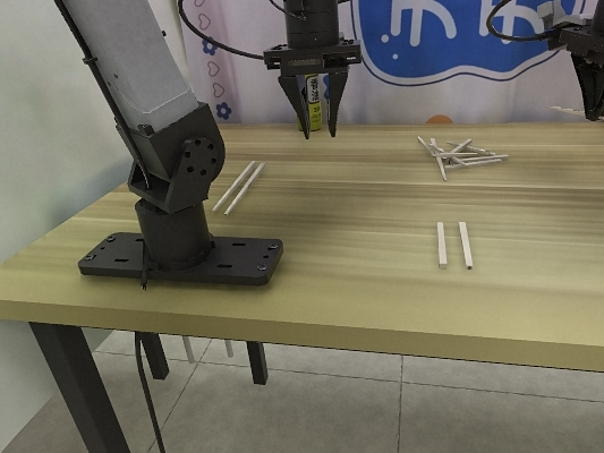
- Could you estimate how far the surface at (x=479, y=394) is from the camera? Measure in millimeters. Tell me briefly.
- The surface at (x=479, y=394) sits about 1208 millimetres away.
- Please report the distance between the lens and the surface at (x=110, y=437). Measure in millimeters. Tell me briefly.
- It's 631 millimetres away.
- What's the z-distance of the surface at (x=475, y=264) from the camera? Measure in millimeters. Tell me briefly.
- About 444 millimetres from the camera.
